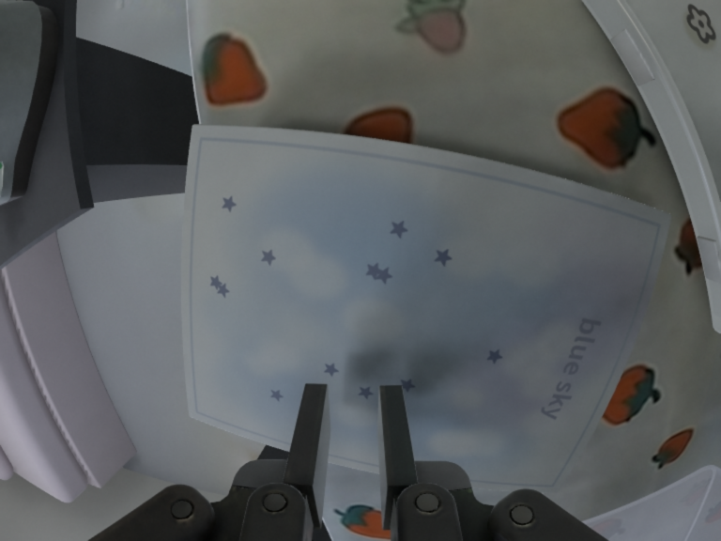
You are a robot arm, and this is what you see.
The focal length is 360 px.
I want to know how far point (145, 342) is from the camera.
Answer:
~108.7 centimetres
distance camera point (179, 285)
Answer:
~100.2 centimetres
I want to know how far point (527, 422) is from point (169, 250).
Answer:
~109.0 centimetres
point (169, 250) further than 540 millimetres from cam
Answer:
yes
